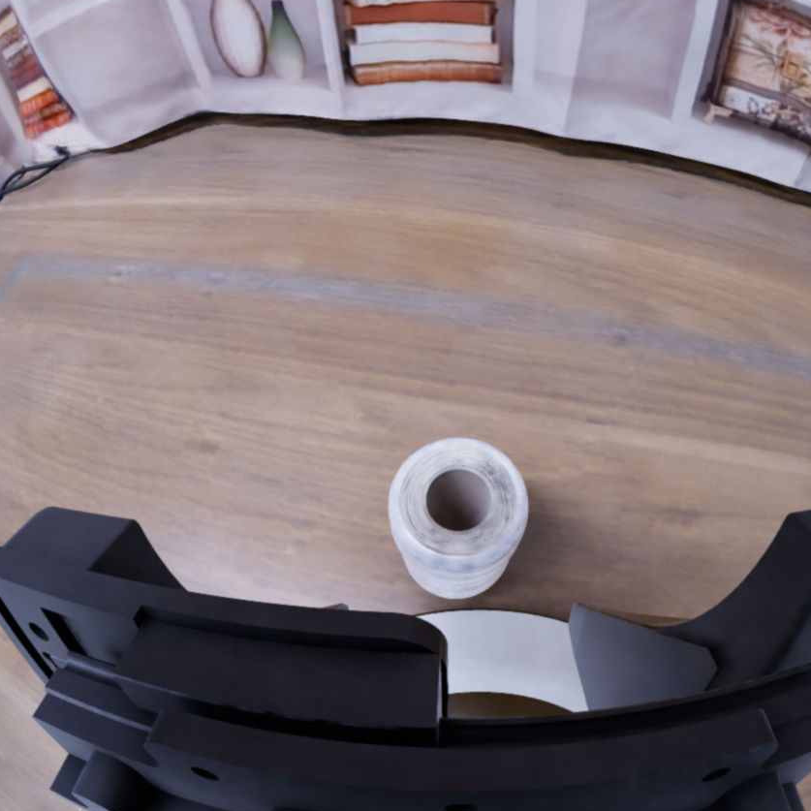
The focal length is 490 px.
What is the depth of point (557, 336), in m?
0.31
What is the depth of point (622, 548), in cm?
23.9
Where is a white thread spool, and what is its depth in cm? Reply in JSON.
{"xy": [452, 554], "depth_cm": 15.1}
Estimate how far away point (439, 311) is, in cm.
32.9
